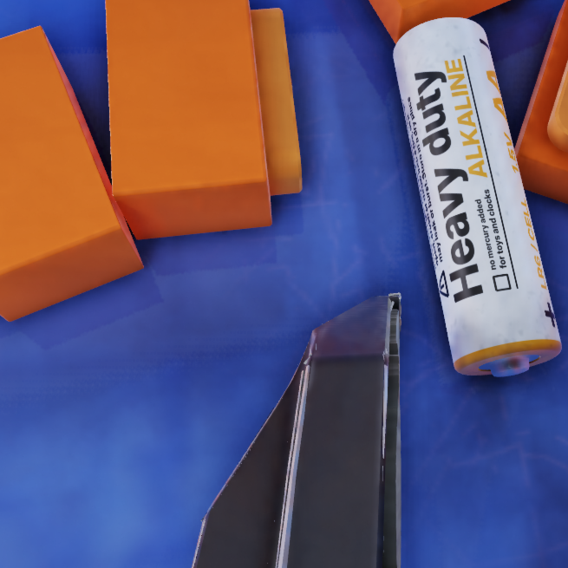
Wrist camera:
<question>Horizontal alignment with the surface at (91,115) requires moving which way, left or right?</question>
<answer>left</answer>
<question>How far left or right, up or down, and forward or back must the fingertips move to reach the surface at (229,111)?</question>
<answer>33 millimetres left, 20 millimetres up and 15 millimetres forward</answer>
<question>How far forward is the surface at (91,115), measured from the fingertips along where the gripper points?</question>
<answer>30 millimetres</answer>
